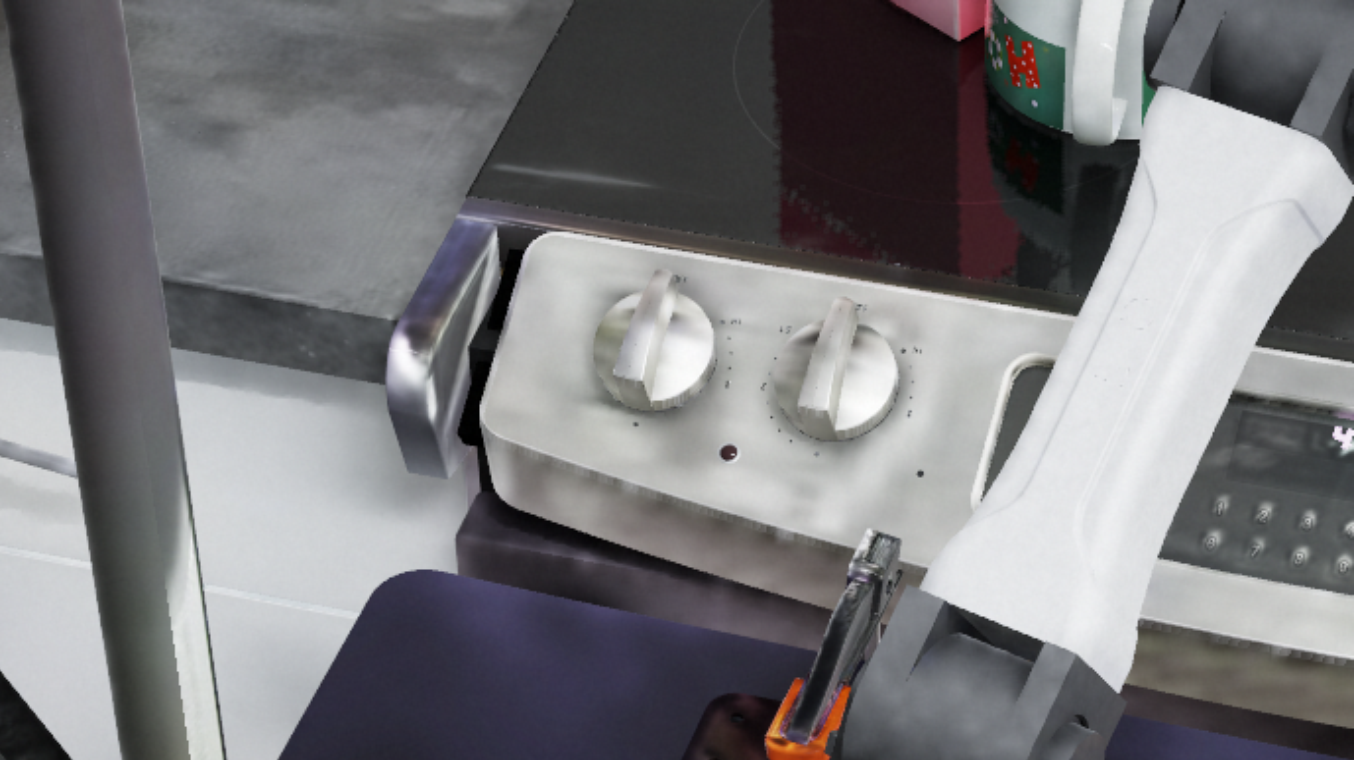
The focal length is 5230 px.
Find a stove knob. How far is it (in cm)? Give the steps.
Position in the image: (641, 358)
Opposite edges: (607, 390), (702, 310)
Apparent span = sqrt((702 - 607)^2 + (390 - 310)^2) = 124 px
True span: about 5.2 cm
Depth = focal length * true span / apparent span = 5230 * 5.2 / 124 = 219.3 cm
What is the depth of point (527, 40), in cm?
234.1
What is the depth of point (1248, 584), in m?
2.10
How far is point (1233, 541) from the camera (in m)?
2.12
